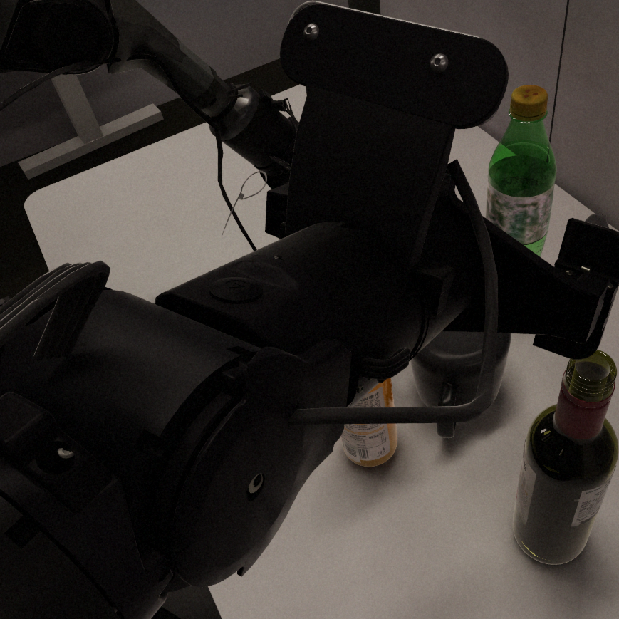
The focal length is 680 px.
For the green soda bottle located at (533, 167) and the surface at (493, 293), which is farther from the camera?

The green soda bottle located at (533, 167).

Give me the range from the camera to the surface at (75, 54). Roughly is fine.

53cm.

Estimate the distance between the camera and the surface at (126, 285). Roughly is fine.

84cm.

